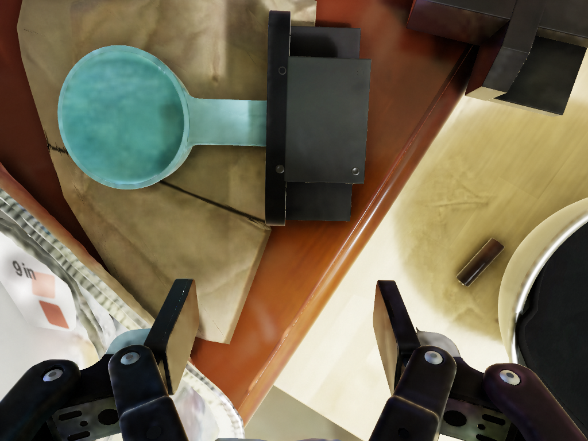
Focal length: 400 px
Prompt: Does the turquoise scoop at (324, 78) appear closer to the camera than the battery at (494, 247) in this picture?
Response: yes

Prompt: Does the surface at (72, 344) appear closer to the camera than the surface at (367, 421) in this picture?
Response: yes

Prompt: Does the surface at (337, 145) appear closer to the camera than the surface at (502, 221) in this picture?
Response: yes

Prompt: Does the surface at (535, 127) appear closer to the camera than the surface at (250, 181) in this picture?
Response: no

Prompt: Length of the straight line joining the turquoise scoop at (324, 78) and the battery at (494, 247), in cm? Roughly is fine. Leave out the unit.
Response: 27

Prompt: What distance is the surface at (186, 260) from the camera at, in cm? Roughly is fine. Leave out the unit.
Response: 25

